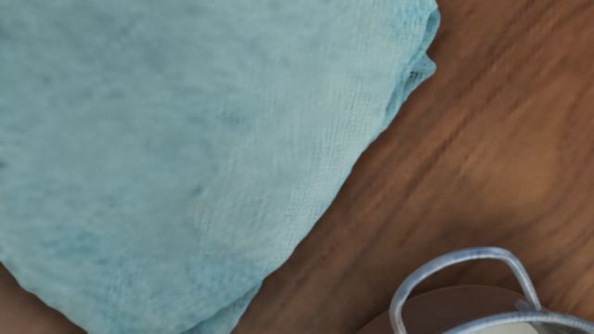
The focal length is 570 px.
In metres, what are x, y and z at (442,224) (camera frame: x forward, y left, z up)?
(0.157, -0.040, -0.016)

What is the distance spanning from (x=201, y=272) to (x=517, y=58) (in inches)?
3.87

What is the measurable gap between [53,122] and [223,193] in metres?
0.04

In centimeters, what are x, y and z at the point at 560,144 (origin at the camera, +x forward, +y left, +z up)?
(15.9, -7.4, 0.6)

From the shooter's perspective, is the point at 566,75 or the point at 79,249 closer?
the point at 79,249

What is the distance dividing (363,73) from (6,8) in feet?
0.25

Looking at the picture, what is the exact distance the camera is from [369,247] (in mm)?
154

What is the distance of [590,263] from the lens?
17.1 cm

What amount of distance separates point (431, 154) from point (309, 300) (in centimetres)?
5.1

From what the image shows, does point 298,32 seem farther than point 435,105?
No

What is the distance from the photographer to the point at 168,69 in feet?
0.40

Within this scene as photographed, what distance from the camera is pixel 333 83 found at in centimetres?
13.1

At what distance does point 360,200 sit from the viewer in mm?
150

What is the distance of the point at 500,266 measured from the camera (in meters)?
0.16

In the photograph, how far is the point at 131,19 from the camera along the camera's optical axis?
119 millimetres

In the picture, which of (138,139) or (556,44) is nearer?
(138,139)

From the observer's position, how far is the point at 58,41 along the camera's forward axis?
0.383 feet

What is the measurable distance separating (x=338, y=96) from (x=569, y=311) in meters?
0.10

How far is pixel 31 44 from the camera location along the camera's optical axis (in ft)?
0.38

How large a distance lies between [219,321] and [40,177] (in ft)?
0.18

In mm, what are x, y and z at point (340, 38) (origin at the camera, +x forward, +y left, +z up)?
(129, -10, 29)
